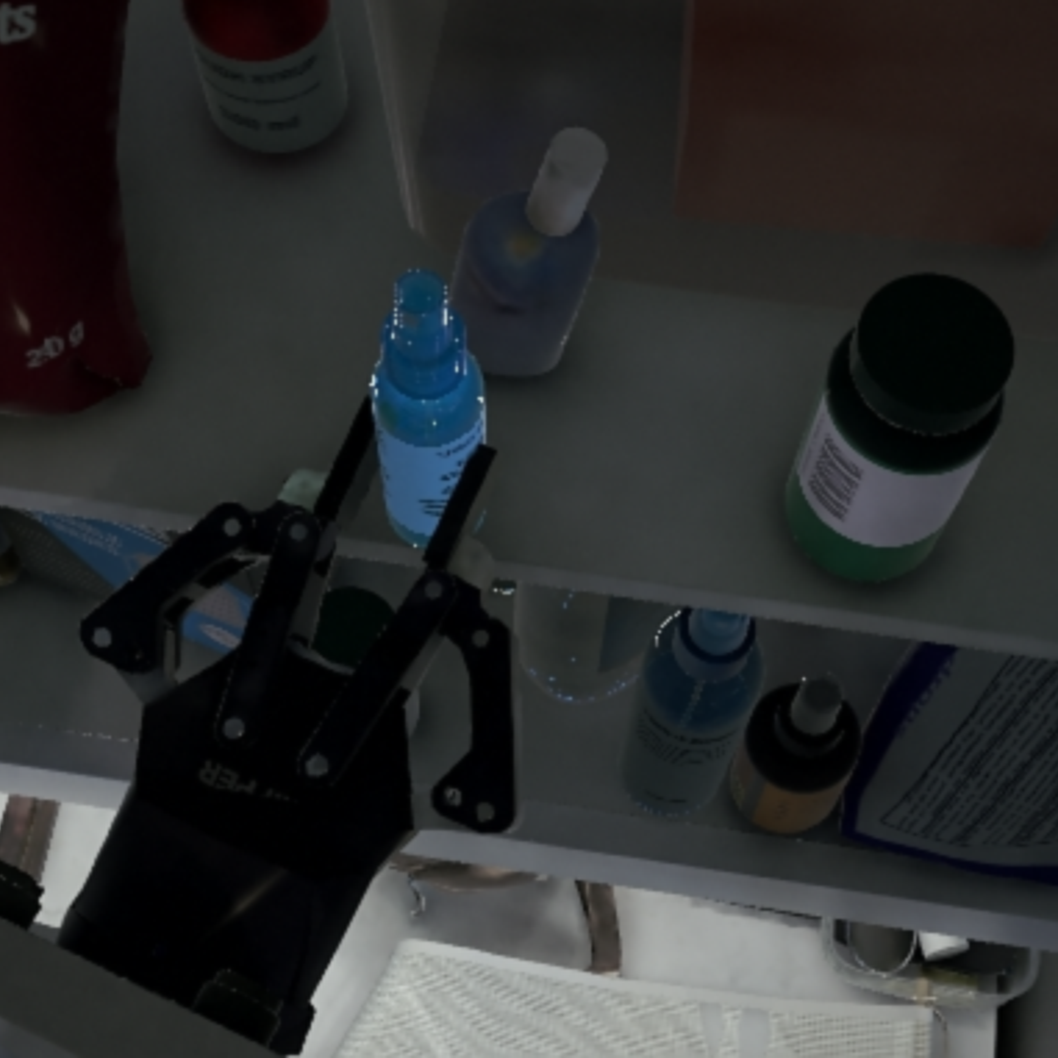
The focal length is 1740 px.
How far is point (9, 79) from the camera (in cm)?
50.6
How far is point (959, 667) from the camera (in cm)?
71.1
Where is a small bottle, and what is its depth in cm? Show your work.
Position in the image: (498, 284)
Endpoints: (455, 265), (579, 306)
Size in pixels = sqrt((579 - 455)^2 + (306 - 265)^2) = 131 px
Real size: about 3.9 cm
Depth = focal length * real size / size in pixels = 1740 * 3.9 / 131 = 51.8 cm
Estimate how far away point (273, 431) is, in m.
0.555
